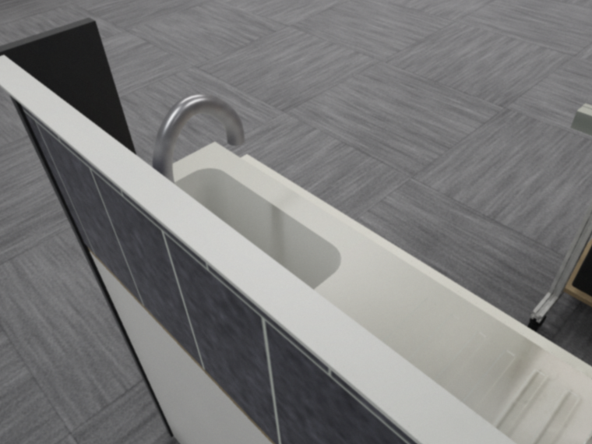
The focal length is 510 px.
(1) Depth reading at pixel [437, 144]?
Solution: Seen from the camera, pixel [437, 144] lies at a depth of 1496 millimetres.
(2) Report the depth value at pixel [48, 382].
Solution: Pixel [48, 382] is at a depth of 968 millimetres.
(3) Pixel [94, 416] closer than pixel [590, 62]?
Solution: Yes
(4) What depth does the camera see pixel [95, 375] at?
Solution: The camera's distance to pixel [95, 375] comes out to 977 millimetres.
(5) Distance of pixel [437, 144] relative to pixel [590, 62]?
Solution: The Euclidean distance from pixel [590, 62] to pixel [437, 144] measures 812 millimetres.
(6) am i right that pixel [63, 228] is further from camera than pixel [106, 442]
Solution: Yes
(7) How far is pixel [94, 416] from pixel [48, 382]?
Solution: Pixel [94, 416] and pixel [48, 382] are 129 millimetres apart.
